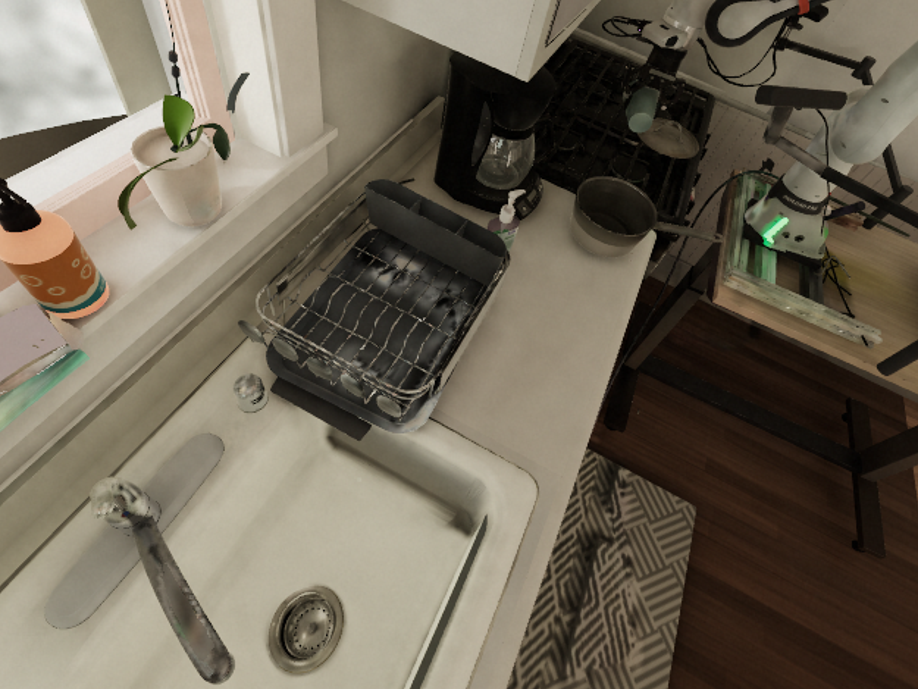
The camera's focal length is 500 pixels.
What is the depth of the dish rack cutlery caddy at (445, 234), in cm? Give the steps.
True size ≈ 29.3 cm
Edges: (365, 192), (500, 264)
Apparent size = √((500 - 365)² + (264 - 192)²) = 153 px
Depth = focal length · true size / apparent size = 500 · 29.3 / 153 = 95.8 cm
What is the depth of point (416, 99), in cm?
116.2
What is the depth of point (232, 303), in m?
0.824
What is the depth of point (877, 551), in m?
1.695
